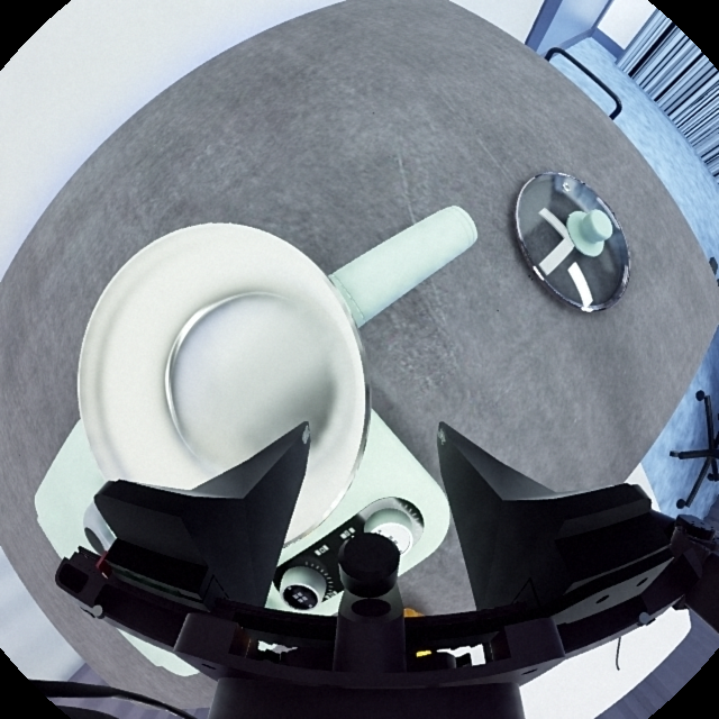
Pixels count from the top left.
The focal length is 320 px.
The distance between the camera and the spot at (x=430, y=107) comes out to 27.3 cm.
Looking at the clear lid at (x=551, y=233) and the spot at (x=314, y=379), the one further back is the clear lid at (x=551, y=233).
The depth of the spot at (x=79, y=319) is 27.2 cm.
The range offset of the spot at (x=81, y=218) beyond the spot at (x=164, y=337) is 8.3 cm.
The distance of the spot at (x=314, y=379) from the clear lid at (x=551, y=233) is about 25.4 cm.
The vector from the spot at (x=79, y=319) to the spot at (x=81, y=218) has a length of 14.5 cm.
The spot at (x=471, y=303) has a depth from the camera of 26.5 cm.
